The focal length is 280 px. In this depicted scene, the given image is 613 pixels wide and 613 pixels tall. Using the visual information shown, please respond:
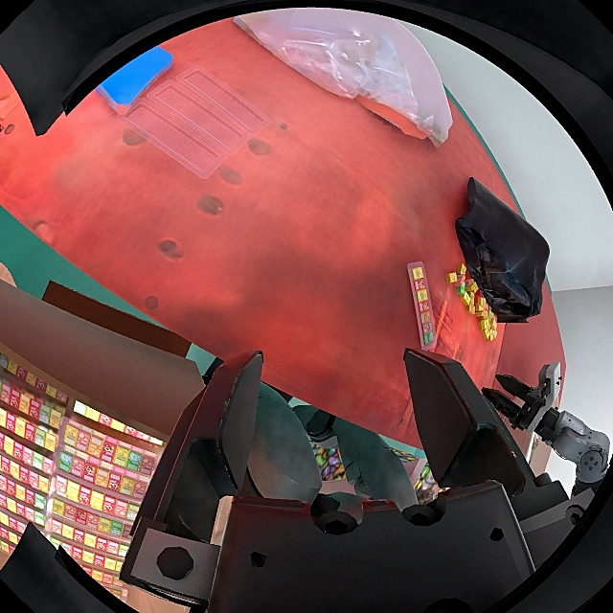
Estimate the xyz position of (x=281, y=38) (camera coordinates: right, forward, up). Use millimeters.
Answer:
(-39, 296, 415)

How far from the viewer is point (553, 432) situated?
0.27 m

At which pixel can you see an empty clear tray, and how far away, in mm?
[177,135], 249 mm

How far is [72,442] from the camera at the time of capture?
224 mm

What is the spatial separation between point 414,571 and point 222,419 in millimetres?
53

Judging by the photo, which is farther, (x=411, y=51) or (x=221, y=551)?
(x=411, y=51)

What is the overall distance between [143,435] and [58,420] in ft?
0.42

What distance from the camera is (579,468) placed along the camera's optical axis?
22.8cm

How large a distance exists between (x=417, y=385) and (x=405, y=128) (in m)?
0.47

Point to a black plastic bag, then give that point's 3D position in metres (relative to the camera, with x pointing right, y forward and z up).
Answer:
(520,268), at (0.445, 0.466, 0.079)

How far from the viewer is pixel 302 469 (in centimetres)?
28.1

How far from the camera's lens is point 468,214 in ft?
1.50

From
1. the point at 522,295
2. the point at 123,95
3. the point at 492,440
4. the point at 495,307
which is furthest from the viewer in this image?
the point at 495,307

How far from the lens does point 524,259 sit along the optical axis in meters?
0.45

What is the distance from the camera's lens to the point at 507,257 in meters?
0.45

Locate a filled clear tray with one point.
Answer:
[427, 334]

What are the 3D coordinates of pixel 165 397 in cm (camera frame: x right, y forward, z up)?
(-8.6, 15.2, -5.6)

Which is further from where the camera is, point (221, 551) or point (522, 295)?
point (522, 295)

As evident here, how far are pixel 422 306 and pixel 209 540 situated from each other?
1.358 feet

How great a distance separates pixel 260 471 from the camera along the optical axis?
26.5cm
